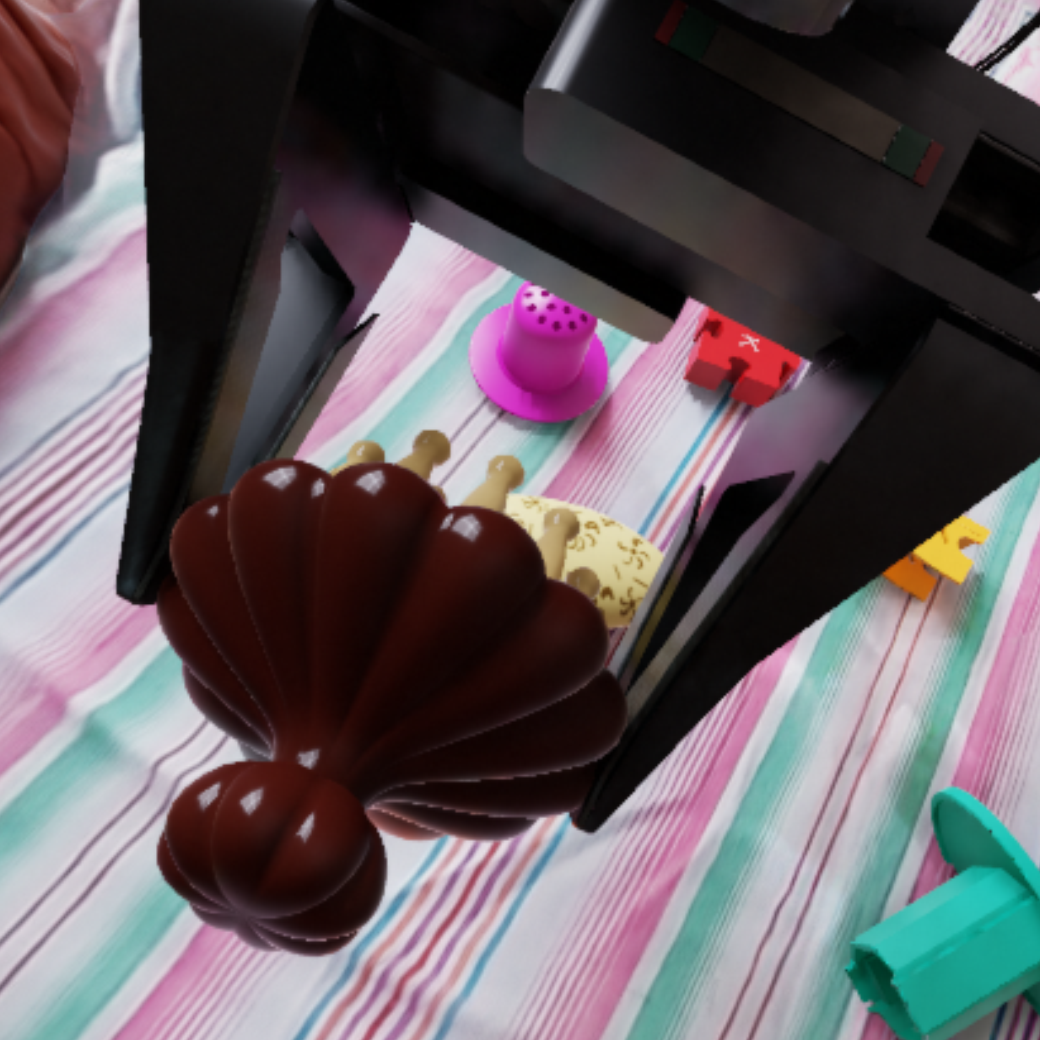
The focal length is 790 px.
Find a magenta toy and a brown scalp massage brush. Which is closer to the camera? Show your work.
Magenta toy: pixel (532, 373), depth ≈ 30.1 cm
Brown scalp massage brush: pixel (327, 661), depth ≈ 9.2 cm
Compare the depths: 9.2 < 30.1
Closer: brown scalp massage brush
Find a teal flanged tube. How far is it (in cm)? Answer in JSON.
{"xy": [1000, 899], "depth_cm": 24.1}
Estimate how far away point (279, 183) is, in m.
0.09
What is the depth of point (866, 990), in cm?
25.2
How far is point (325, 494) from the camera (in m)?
0.09
